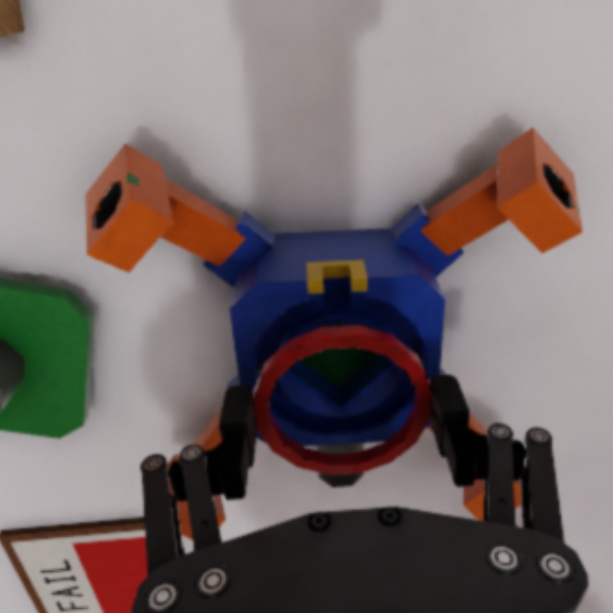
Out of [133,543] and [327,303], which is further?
[133,543]

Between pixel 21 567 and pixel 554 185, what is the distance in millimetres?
310

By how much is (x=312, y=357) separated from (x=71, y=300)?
0.09 metres

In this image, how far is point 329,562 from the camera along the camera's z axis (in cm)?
11.9

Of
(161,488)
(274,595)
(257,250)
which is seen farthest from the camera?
(257,250)

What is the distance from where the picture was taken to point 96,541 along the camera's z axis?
29.3cm

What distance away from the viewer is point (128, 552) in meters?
0.30

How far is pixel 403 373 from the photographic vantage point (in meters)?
0.20

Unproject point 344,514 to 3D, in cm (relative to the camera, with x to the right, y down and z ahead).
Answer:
(0.9, 4.7, 12.9)

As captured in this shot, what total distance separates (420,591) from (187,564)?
0.158ft

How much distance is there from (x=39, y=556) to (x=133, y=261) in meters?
0.21

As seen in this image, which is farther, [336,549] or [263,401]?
[263,401]

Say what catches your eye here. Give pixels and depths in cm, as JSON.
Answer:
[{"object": "housing", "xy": [407, 307], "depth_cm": 18.2}, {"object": "seal", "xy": [421, 381], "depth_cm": 17.2}]

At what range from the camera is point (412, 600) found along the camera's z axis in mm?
110

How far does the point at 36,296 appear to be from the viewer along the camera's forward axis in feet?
0.69

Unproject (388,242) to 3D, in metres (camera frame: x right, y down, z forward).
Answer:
(0.030, -0.023, 0.199)

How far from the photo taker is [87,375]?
0.23 m

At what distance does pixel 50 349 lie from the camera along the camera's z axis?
0.22 metres
